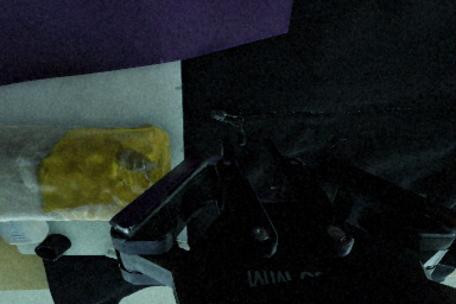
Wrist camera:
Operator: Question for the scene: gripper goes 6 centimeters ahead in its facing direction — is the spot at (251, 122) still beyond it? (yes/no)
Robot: No.
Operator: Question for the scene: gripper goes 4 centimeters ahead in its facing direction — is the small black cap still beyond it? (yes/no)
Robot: No.
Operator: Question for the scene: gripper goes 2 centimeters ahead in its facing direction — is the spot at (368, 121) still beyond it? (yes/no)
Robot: Yes.
